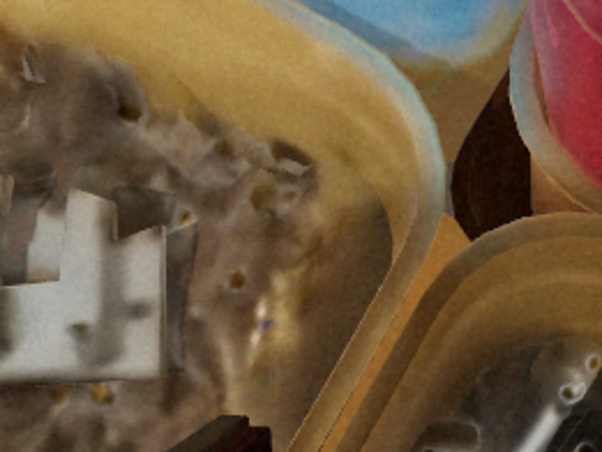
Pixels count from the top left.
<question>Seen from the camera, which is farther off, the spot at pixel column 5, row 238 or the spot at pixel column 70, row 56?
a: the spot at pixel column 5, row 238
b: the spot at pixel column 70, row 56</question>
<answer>b</answer>
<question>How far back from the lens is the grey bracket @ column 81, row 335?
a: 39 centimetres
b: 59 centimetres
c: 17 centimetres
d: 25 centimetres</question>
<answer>c</answer>
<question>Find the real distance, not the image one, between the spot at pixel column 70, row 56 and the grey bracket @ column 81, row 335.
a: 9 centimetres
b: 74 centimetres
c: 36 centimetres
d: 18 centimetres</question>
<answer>a</answer>
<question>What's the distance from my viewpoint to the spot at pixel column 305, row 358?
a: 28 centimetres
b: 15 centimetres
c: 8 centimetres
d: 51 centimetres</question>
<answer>b</answer>
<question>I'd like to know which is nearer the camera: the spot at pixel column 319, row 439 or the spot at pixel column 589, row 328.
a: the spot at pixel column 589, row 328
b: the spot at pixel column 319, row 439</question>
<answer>b</answer>
